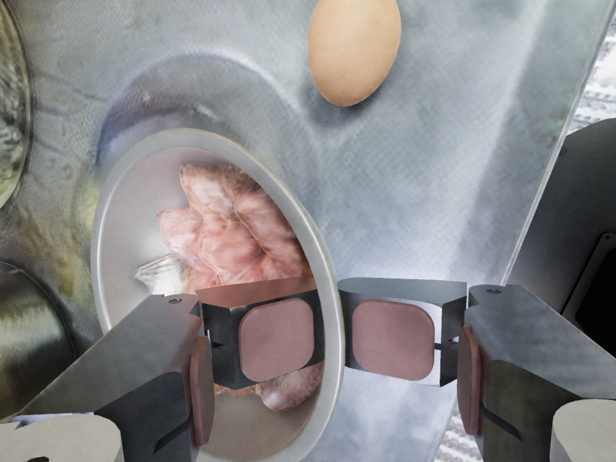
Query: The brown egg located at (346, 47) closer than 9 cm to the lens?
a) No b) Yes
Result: a)
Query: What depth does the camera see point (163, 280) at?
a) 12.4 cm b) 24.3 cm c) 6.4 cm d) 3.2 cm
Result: b)
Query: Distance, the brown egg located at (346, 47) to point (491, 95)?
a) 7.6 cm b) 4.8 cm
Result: a)
